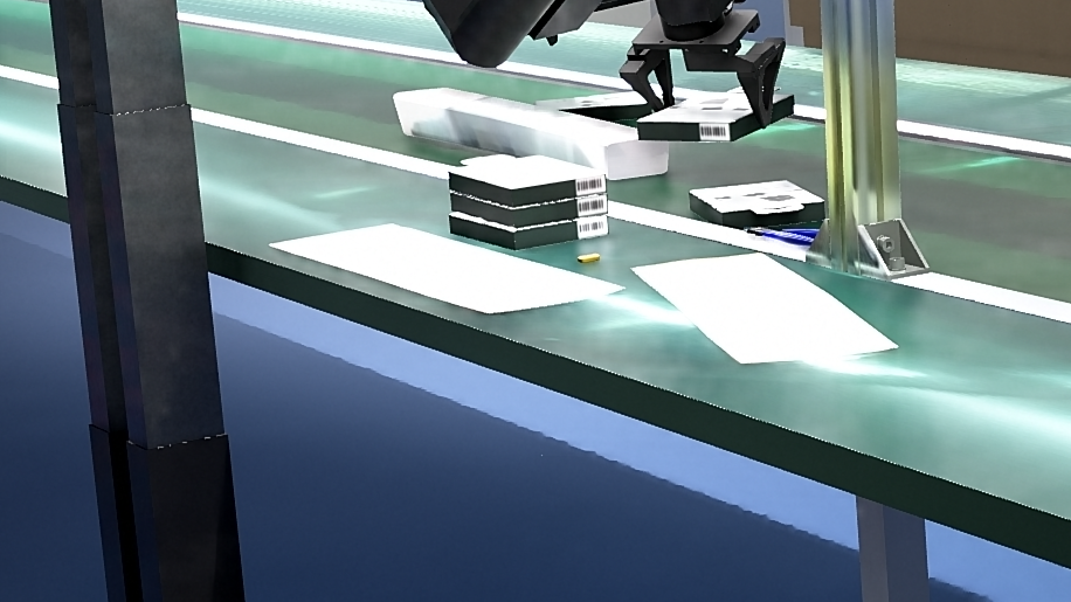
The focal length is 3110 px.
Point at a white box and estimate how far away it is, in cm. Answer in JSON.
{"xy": [691, 119], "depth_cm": 278.3}
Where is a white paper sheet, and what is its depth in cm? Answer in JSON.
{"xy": [420, 260], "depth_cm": 271.5}
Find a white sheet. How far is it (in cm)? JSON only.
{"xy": [740, 290], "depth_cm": 247.1}
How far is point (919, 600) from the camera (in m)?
2.554
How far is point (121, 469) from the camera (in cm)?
289.4
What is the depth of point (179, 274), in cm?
280.3
